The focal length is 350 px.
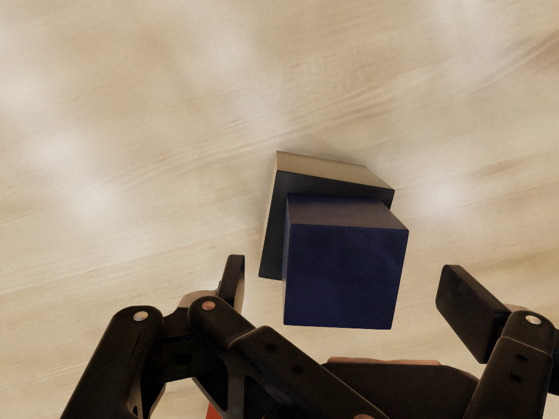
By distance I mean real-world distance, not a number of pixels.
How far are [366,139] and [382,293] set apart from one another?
13.0 centimetres

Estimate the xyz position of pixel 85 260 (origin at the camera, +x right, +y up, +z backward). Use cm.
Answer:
(-15.3, -4.0, -27.9)

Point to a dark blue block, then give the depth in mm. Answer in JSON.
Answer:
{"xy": [343, 251], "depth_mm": 148}

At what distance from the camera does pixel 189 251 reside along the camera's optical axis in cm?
27.7

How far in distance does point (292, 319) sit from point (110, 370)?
91mm

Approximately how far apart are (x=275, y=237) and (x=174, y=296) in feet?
0.444

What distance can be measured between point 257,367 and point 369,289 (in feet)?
0.281

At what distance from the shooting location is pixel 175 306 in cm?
29.3

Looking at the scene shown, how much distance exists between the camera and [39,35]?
229 mm

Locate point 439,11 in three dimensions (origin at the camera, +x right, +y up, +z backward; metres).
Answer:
(0.102, 0.127, -0.225)

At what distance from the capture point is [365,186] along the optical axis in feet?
0.626

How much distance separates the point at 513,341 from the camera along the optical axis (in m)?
0.092

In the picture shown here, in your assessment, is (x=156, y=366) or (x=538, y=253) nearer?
(x=156, y=366)

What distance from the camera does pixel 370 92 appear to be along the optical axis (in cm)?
24.0

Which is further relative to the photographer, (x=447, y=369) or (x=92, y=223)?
(x=92, y=223)

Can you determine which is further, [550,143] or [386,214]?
[550,143]

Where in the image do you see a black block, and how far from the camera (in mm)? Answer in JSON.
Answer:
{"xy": [285, 170], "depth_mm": 191}

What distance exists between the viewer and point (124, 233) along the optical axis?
0.894ft

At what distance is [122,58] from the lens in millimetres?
233
